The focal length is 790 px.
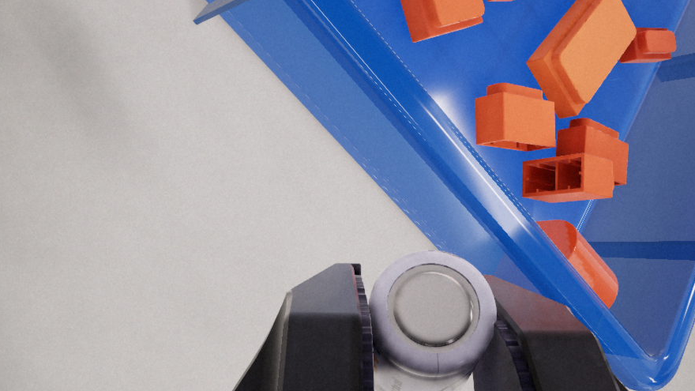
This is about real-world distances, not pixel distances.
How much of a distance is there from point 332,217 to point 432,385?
0.192 metres

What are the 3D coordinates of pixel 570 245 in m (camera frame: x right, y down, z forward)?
(0.084, 0.019, 0.300)

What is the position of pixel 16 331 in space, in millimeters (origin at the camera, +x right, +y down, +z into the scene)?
(-89, 37, 213)

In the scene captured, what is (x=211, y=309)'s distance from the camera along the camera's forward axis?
248 millimetres

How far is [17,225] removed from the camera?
0.706 ft

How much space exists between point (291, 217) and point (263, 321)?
0.036 metres

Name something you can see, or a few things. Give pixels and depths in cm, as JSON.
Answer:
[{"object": "long orange block", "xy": [565, 80], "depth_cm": 33.9}]

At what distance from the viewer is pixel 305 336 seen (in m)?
0.073

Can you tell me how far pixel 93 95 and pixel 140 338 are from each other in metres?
0.073

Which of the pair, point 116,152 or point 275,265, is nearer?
point 116,152

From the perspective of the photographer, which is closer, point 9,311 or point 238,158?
point 9,311

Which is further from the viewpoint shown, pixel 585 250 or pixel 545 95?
pixel 545 95

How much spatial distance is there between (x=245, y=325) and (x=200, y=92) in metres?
0.076

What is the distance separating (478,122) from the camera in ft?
1.045

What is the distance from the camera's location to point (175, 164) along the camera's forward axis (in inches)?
9.62

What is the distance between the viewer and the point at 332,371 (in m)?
0.069

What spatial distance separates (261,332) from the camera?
258 millimetres

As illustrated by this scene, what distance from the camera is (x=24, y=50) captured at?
0.721 ft
